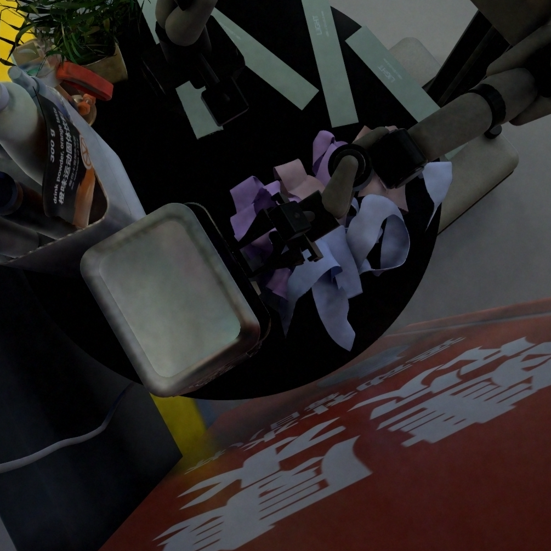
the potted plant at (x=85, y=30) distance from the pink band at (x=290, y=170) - 0.41 m
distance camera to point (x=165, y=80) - 0.76 m
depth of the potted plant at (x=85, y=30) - 0.83 m
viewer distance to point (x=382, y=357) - 1.16 m
